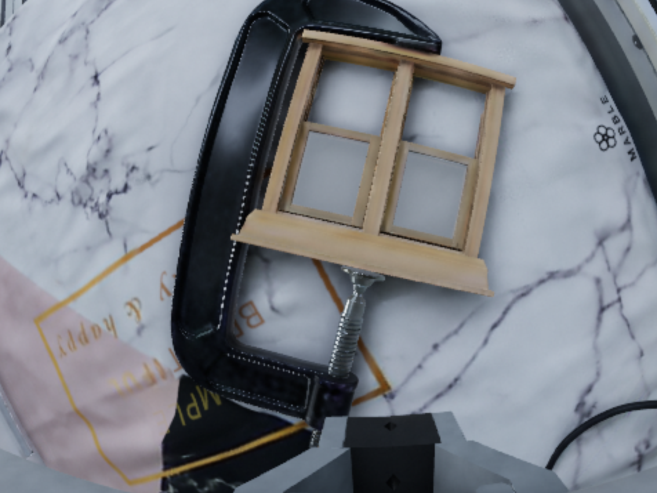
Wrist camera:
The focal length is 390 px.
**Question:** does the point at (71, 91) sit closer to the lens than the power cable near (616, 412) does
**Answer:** no

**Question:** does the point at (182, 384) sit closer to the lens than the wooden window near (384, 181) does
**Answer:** no

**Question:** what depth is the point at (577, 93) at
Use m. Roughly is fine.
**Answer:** 0.23 m

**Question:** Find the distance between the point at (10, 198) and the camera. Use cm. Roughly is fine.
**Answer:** 28 cm

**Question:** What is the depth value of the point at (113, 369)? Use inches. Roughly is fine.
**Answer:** 11 in

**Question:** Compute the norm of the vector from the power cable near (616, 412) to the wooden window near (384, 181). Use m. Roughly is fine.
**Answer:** 0.24 m

